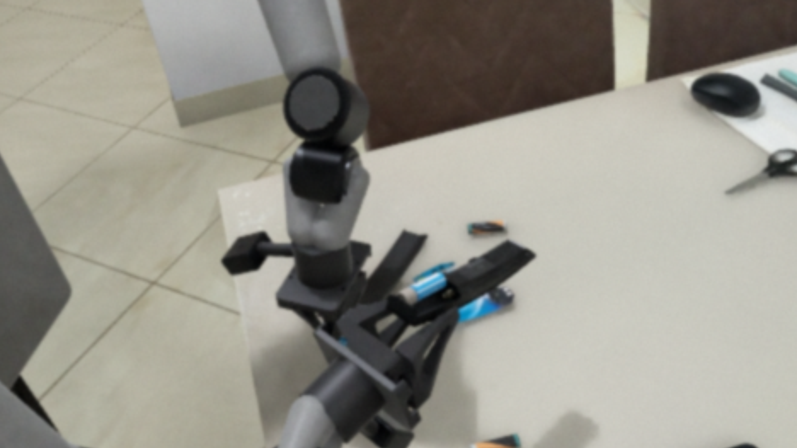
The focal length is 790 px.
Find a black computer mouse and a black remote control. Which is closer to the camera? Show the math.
Black computer mouse: pixel (704, 89), depth ≈ 112.7 cm
Black remote control: pixel (481, 276), depth ≈ 69.1 cm
Compare the depths: 69.1 < 112.7
Closer to the camera: black remote control
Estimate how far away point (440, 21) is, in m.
1.200
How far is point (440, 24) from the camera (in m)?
1.202
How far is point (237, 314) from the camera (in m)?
2.149
